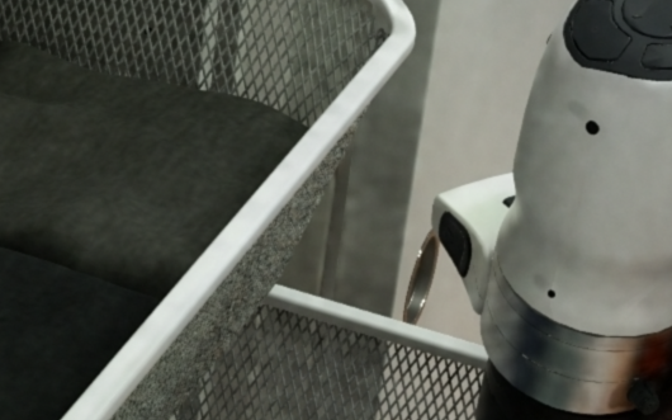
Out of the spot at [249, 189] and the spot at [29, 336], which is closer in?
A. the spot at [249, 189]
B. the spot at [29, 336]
B
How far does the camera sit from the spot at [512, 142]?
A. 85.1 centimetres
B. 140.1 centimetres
B
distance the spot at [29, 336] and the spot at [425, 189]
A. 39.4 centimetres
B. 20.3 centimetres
A
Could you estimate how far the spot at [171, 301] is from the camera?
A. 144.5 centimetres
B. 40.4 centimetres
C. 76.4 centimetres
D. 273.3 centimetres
C
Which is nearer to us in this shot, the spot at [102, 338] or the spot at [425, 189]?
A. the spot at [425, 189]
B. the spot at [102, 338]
B
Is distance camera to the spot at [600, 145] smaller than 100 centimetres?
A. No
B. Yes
B
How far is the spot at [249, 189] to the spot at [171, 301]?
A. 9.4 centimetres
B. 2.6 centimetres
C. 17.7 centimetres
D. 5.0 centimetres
C
